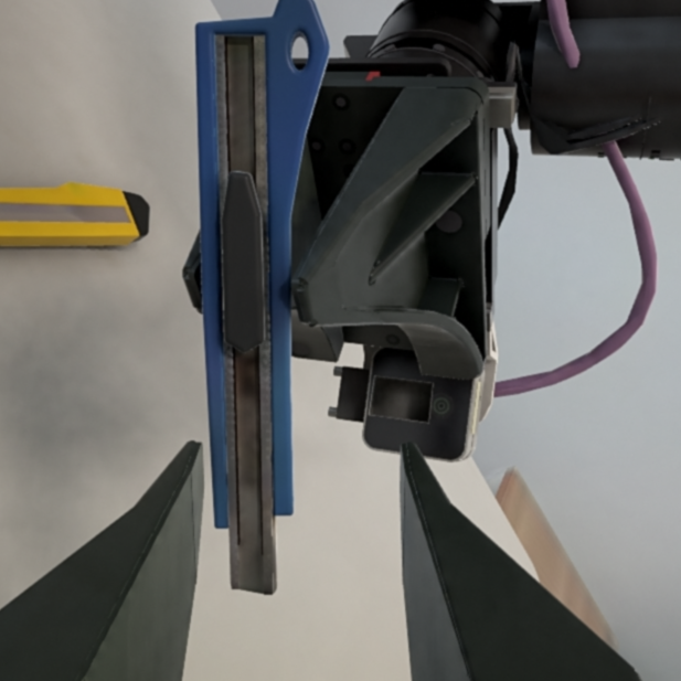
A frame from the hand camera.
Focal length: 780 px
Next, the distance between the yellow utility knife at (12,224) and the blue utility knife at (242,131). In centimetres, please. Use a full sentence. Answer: Measured point to point, the yellow utility knife at (12,224) and the blue utility knife at (242,131) are 24.7 cm apart.
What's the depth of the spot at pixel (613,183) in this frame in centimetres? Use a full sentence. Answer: The spot at pixel (613,183) is at a depth of 123.7 cm.
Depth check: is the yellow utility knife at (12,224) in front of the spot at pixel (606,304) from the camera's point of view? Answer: Yep.
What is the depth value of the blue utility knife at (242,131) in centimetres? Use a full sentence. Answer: The depth at the blue utility knife at (242,131) is 15.8 cm.
